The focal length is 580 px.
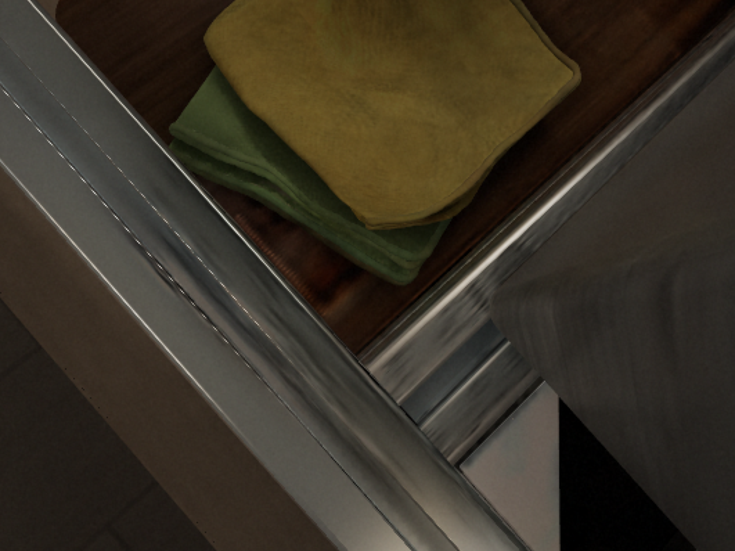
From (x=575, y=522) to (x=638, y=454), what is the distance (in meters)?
0.07

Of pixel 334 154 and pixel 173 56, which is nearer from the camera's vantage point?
pixel 334 154

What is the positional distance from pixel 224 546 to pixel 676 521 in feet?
0.76

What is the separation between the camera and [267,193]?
0.664 ft

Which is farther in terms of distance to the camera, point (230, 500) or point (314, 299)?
point (230, 500)

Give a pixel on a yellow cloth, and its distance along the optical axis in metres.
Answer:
[367, 25], 0.204 metres

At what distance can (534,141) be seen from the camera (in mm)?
226

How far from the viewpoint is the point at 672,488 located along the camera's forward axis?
0.496 ft

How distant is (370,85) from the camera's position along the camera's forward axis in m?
0.20

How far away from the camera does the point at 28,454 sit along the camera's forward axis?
97.2 centimetres

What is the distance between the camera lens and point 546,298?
5.28 inches

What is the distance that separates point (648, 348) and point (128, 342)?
280 mm

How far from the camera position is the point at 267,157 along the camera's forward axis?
0.20 metres

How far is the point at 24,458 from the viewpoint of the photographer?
3.184 ft

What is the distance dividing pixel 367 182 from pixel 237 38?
0.07m

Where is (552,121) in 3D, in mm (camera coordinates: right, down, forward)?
(75, -62, 229)

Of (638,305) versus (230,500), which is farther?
(230,500)

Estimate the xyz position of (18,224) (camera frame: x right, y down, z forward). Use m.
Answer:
(-0.193, -0.028, 0.320)
